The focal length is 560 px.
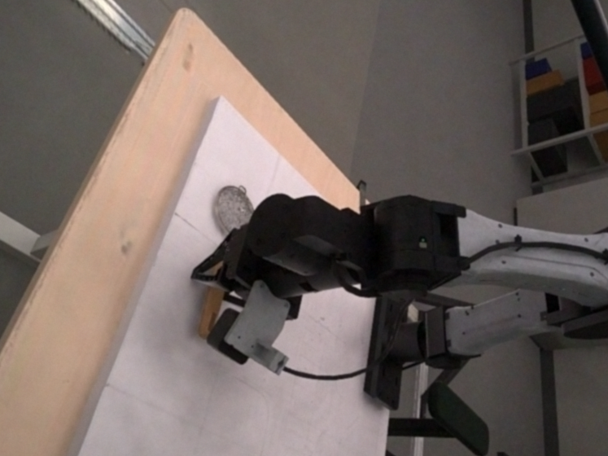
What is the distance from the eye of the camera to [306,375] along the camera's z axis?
0.610 m

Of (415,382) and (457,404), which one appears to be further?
(415,382)

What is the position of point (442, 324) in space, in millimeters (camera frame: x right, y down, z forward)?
(198, 138, 808)

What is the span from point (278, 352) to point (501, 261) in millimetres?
220

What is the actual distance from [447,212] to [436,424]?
2.689ft

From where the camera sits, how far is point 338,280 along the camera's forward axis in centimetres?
47.9

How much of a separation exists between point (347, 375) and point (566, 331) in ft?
0.778

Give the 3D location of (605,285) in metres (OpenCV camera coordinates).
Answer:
(0.275, 0.052, 0.517)

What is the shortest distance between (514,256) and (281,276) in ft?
0.705

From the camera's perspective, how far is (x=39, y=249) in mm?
1082

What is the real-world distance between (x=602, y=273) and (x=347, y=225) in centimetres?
24.1

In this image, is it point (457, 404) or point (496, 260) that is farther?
point (457, 404)

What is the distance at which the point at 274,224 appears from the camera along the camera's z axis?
0.471 meters

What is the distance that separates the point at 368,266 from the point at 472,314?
1.029ft

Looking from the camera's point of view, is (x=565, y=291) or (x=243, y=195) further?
(x=243, y=195)

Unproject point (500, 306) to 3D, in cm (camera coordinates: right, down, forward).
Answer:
(24.5, 9.8, 70.3)

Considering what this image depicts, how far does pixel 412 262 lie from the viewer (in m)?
0.464

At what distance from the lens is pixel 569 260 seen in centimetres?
51.0

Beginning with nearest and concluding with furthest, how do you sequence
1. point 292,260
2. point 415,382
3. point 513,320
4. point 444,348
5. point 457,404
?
point 292,260 → point 513,320 → point 444,348 → point 457,404 → point 415,382

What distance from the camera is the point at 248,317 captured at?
538mm

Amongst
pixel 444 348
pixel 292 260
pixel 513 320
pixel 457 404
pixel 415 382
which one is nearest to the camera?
pixel 292 260

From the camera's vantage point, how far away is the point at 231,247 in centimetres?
56.9

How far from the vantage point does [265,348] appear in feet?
1.805
